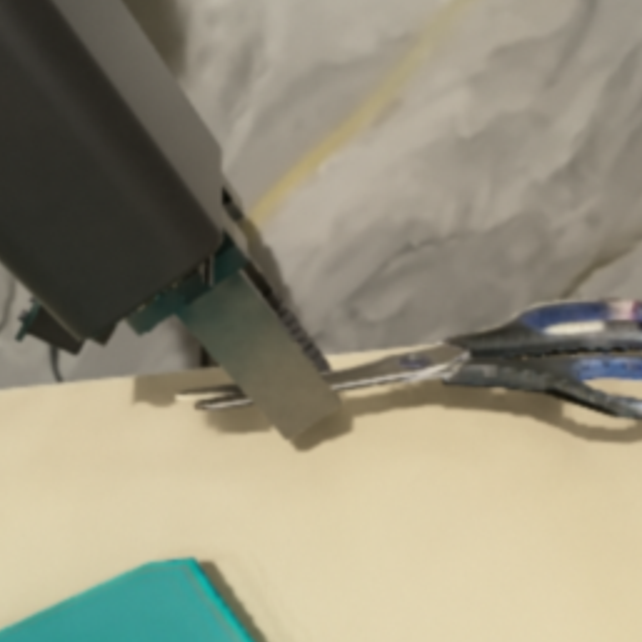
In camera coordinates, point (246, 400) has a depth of 247 mm.
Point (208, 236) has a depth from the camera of 166 mm.
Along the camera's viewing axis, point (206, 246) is 165 mm out.
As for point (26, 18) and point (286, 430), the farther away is point (286, 430).
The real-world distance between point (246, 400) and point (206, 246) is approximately 93 mm.
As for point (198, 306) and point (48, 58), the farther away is point (198, 306).
